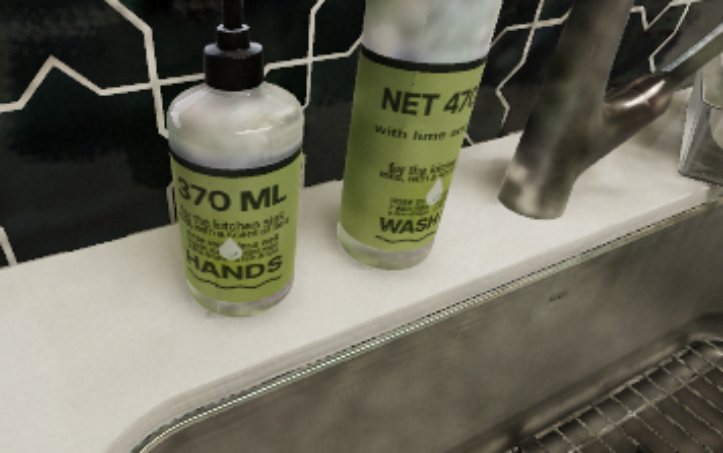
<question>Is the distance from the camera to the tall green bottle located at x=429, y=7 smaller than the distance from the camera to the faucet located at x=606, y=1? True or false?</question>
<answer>True.</answer>
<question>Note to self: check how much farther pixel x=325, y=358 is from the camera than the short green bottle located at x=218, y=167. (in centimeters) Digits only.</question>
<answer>7.8</answer>
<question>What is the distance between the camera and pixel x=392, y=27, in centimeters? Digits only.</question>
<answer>22.9</answer>
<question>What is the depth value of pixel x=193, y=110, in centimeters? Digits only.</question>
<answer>19.9</answer>
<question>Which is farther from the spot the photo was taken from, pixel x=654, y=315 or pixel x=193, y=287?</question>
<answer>pixel x=654, y=315</answer>
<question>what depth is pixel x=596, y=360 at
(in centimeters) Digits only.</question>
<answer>52.6</answer>
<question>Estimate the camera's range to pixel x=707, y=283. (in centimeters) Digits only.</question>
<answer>58.9</answer>
